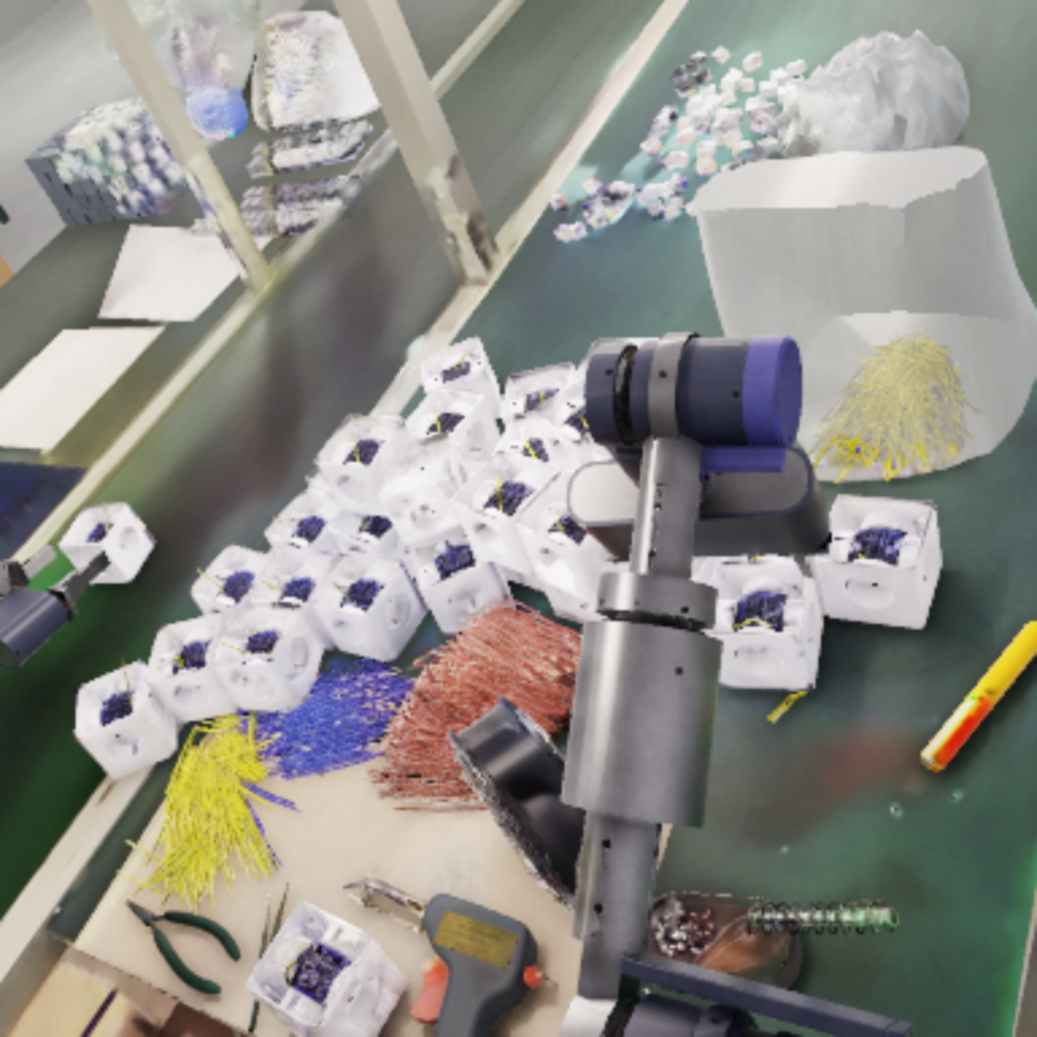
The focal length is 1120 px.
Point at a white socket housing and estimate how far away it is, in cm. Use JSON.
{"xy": [133, 719], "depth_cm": 112.1}
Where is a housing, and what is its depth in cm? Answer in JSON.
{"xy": [244, 571], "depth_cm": 124.4}
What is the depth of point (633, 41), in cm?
206.0
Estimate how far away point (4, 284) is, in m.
2.429
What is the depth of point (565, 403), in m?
1.095
